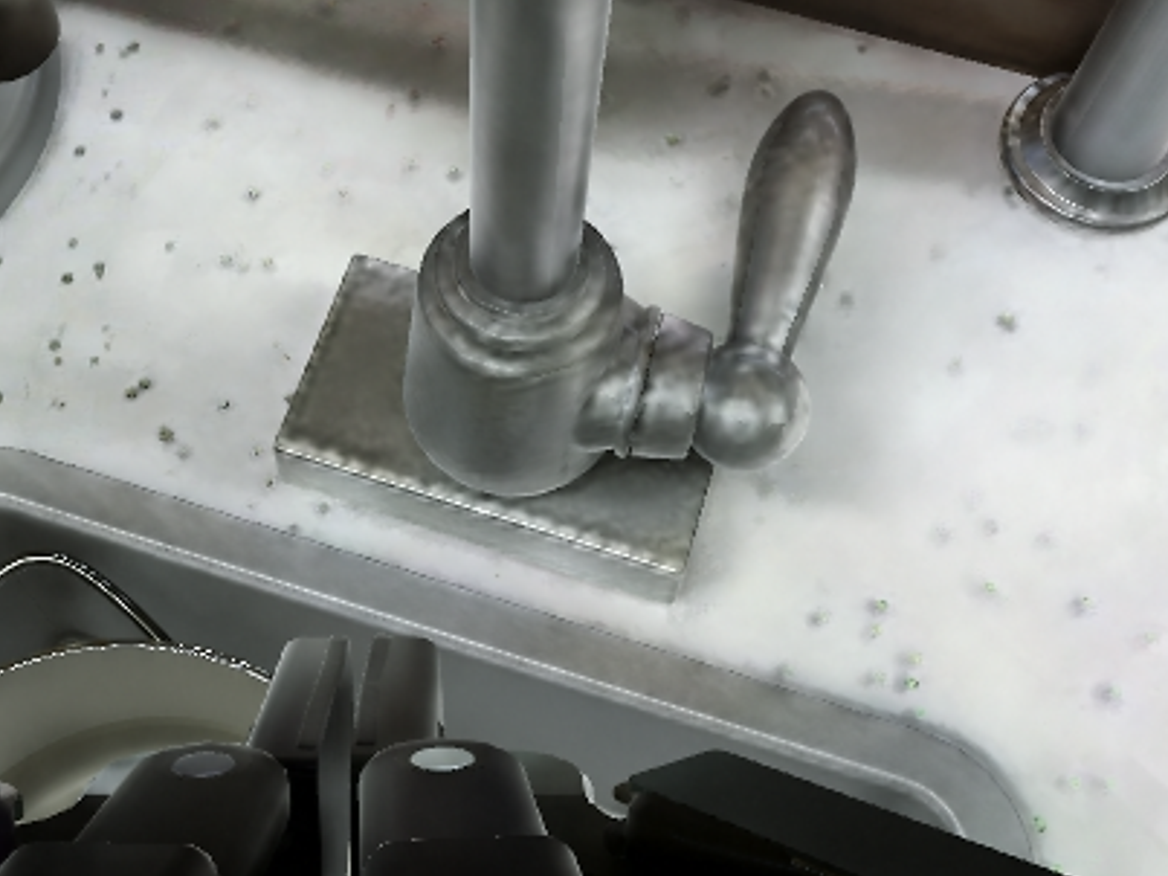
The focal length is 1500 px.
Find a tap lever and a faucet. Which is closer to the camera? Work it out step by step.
Tap lever: pixel (815, 166), depth ≈ 28.9 cm
Faucet: pixel (546, 152), depth ≈ 22.2 cm
Compare the depths: 22.2 < 28.9
Closer: faucet
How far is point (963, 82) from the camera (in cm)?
37.1
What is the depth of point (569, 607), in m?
0.32
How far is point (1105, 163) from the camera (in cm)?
34.4
